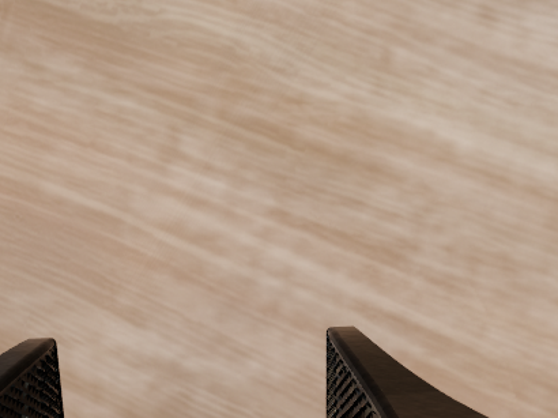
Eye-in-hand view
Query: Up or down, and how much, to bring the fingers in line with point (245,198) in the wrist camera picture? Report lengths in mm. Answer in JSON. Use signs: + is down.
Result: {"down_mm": -4}
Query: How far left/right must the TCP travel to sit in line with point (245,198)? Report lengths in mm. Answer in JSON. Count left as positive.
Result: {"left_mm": -12}
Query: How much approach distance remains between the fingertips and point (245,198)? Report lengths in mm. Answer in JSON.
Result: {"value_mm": 123}
